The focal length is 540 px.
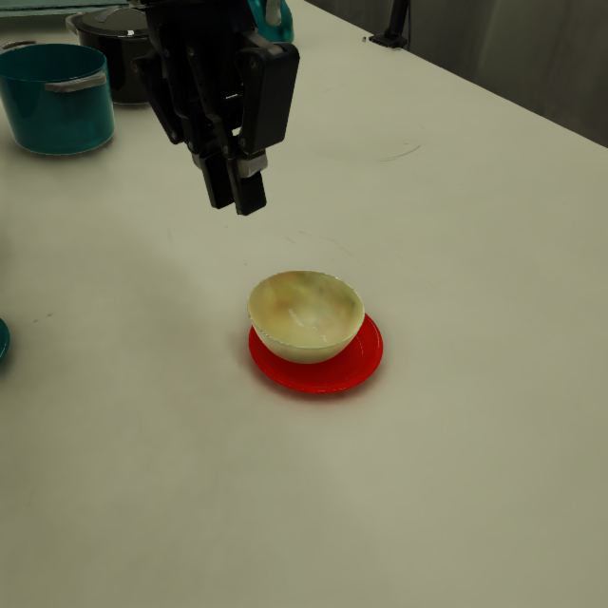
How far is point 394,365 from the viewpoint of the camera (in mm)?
394

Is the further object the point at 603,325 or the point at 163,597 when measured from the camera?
the point at 603,325

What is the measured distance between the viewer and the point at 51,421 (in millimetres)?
339

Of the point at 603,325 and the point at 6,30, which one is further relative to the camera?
the point at 6,30

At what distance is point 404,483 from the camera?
12.78 inches

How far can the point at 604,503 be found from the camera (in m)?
0.324

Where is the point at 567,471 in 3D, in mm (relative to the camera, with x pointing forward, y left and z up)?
(338, -164, -104)

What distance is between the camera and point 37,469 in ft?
1.032

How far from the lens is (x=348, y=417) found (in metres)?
0.357

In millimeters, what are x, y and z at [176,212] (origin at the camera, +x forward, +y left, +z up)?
(522, 123, 88)

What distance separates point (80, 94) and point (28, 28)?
475 mm

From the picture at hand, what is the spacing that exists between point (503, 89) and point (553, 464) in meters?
0.856

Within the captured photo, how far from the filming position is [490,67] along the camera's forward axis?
100.1cm

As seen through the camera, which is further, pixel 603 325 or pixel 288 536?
pixel 603 325

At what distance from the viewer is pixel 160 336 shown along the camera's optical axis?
0.399m

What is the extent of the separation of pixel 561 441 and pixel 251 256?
28.1 cm

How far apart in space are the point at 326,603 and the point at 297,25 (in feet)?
3.266
